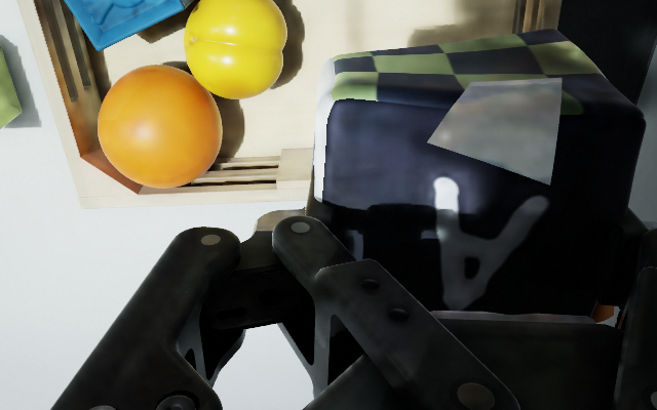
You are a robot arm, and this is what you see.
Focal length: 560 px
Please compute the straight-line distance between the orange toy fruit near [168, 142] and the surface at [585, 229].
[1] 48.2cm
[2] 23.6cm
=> [2] 23.6cm
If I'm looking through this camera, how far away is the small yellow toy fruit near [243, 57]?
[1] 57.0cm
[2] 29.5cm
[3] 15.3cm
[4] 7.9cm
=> [2] 29.5cm
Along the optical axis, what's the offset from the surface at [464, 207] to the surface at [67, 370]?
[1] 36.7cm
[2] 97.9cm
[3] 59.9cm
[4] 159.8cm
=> [1] 36.7cm
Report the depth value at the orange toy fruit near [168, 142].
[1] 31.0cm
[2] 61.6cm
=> [1] 31.0cm
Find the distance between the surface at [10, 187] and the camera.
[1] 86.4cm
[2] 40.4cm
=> [2] 40.4cm
